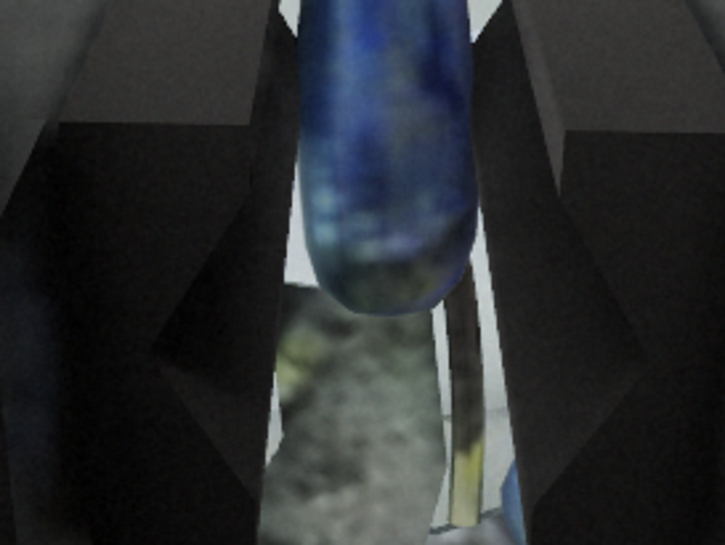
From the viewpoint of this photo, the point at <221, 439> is seven centimetres away.
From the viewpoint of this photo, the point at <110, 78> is six centimetres away.
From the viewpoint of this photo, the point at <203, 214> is six centimetres away.
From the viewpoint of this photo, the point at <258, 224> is eight centimetres away.
